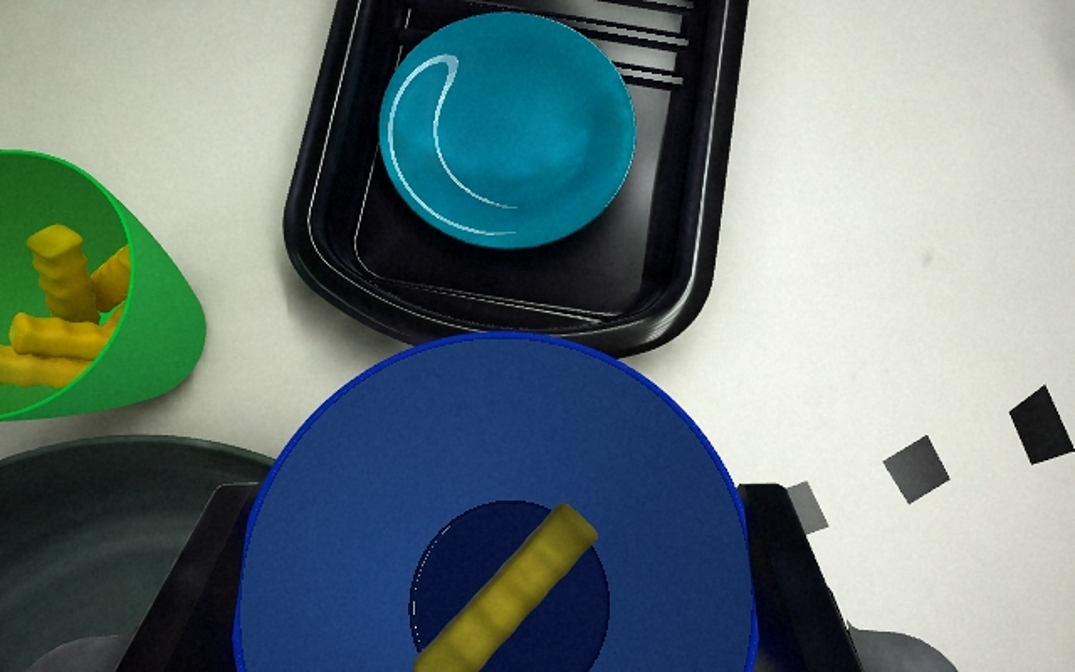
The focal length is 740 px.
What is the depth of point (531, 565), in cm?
16.7
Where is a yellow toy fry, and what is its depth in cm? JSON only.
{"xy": [39, 340], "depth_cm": 23.3}
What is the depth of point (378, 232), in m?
0.288
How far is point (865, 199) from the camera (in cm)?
29.6
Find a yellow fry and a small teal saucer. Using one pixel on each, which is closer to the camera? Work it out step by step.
Yellow fry: pixel (560, 540), depth ≈ 16.9 cm
Small teal saucer: pixel (524, 86), depth ≈ 29.6 cm
Comparison: 16.9 < 29.6
Answer: yellow fry
